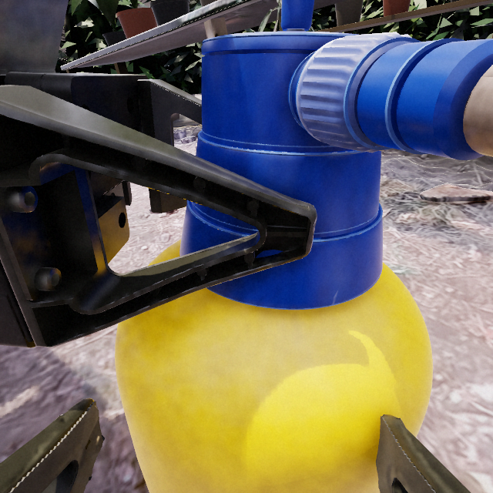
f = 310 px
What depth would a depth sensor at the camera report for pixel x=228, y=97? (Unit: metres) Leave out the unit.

0.080

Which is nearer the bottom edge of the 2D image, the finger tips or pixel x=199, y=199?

the finger tips

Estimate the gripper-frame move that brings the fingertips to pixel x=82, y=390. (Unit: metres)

left: 0.153, down: 0.154, forward: 0.136

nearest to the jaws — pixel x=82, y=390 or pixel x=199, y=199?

pixel x=199, y=199

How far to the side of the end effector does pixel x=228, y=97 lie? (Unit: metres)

left: 0.003

